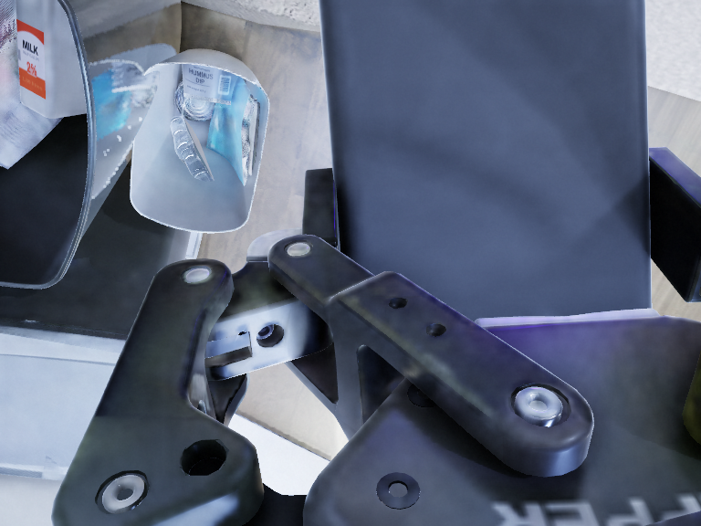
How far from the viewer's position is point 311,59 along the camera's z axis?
4.132ft

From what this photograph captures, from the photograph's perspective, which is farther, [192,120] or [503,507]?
[192,120]

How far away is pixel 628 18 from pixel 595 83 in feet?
0.05

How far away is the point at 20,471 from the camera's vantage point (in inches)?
35.30

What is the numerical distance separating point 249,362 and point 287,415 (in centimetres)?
162.5

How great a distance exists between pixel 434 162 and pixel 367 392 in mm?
62

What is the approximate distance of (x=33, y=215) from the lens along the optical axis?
0.94 metres

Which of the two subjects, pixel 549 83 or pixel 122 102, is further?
pixel 122 102

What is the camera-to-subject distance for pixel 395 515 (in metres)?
0.07

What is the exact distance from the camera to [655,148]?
155 millimetres

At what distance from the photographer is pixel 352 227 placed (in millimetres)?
147

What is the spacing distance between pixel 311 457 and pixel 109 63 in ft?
3.96

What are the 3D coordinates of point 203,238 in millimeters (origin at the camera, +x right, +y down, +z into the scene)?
(-333, -55, 1440)

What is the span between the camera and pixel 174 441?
0.263ft

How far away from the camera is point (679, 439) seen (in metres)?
0.08

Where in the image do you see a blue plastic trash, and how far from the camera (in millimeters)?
(227,142), 1261 millimeters

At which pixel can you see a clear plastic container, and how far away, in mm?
(184, 148), 1214 mm

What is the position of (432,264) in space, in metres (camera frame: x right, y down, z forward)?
(0.019, 0.000, 0.149)
